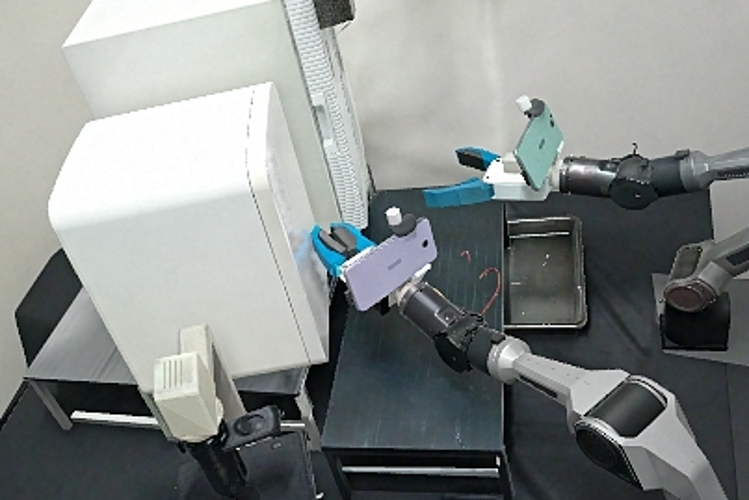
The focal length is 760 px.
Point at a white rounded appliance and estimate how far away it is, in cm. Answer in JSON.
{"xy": [207, 173], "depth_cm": 94.7}
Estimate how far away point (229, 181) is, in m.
0.941
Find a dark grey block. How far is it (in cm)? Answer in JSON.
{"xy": [337, 6], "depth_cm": 110.3}
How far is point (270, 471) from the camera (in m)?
1.007
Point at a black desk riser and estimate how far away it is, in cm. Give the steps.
Location: (383, 396)
Endpoints: (329, 400), (503, 404)
Apparent span = sqrt((503 - 329)^2 + (404 - 400)^2) = 174 px
True span ≈ 24.8 cm
Distance from the camera = focal length * true span / apparent span = 760 * 24.8 / 174 = 108.3 cm
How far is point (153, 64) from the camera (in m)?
1.147
